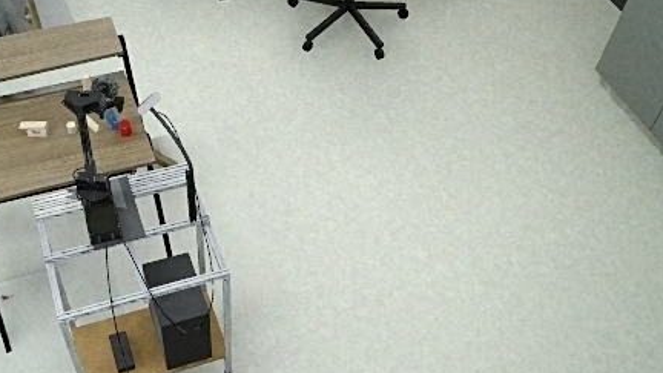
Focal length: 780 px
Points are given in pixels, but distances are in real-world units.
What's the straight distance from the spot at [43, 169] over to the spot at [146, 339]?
0.70 m
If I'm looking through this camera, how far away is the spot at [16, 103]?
2.58 m
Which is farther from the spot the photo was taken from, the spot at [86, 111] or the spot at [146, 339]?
the spot at [146, 339]
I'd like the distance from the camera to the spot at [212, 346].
2.68 m
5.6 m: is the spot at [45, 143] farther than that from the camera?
no
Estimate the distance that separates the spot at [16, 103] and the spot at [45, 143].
0.22 m
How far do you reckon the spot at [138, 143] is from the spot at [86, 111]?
0.43 m
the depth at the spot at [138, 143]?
2.52 m
